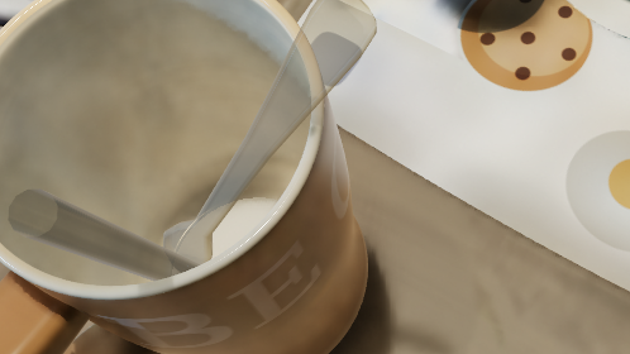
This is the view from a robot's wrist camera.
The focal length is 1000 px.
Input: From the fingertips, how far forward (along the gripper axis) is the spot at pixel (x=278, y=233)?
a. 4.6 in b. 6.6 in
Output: a. 4.6 in
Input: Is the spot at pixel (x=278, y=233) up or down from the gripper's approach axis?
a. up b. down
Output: b. down
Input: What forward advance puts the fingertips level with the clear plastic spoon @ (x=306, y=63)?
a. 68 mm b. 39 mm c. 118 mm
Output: c. 118 mm
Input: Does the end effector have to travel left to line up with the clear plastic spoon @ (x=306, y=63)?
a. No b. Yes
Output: b. Yes
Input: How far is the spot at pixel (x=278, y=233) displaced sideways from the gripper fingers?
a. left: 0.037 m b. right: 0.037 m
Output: a. left: 0.037 m
